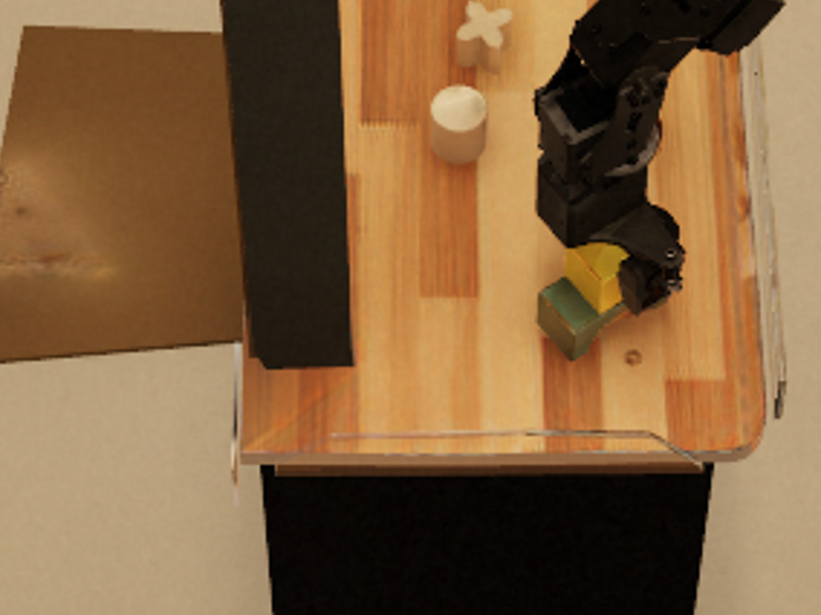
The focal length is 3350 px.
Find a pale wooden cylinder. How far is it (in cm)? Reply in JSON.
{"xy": [449, 122], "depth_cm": 168.3}
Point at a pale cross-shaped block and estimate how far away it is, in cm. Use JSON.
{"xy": [487, 33], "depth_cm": 172.2}
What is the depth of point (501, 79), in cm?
173.6
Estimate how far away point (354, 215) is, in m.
1.687
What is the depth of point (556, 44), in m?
1.749
